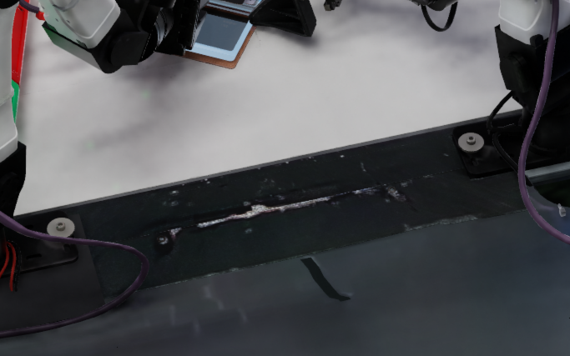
Need depth of the spot at (274, 259) from the camera. Measure in m. Answer in a sentence.
=> The spot at (274, 259) appears at a camera distance of 2.77 m.
distance from camera to the spot at (436, 27) in m? Answer in a sentence.
=> The distance between the lens and the spot at (436, 27) is 2.87 m.
what's the real distance the spot at (274, 259) to the spot at (73, 12)
Measure in m. Answer in a sentence.
=> The straight-line distance between the spot at (274, 259) and the spot at (73, 12) is 0.33 m.
